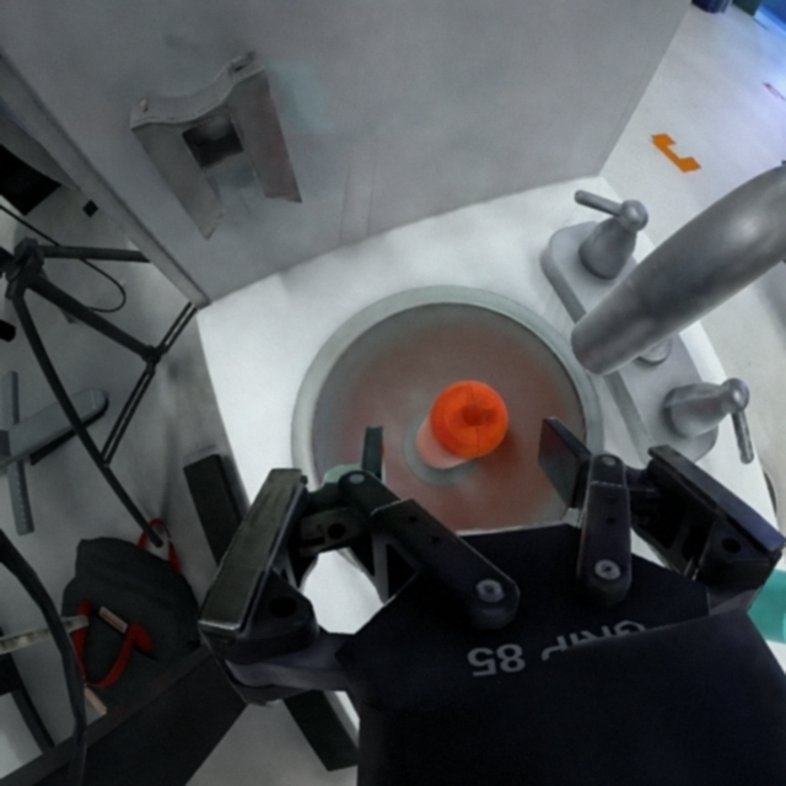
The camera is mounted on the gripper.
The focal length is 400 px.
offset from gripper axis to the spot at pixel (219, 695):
21.2 cm to the left; 33.2 cm down
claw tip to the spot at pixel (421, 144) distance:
14.1 cm
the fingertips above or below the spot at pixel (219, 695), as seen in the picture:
above
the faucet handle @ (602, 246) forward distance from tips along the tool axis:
4.6 cm
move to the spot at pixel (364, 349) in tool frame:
4.4 cm to the left; 2.2 cm up; 6.7 cm forward
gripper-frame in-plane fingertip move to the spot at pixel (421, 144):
1.4 cm to the left; 13.1 cm up
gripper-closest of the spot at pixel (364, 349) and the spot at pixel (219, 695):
the spot at pixel (364, 349)
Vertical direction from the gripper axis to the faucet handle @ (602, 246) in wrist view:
up
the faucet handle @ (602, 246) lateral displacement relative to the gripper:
8.3 cm to the right
